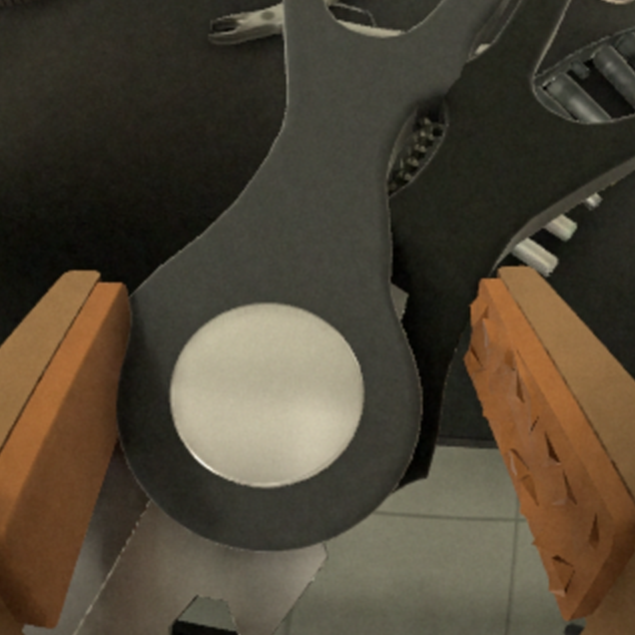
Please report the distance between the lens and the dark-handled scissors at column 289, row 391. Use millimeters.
58 mm.

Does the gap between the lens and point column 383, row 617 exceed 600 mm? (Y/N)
Y

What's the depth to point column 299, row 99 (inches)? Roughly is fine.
It's about 3 in away.

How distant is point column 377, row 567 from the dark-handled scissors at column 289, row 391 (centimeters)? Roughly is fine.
87 cm

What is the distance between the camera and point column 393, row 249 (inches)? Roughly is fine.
Estimated at 3 in.

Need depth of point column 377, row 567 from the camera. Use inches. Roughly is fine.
Estimated at 33 in.

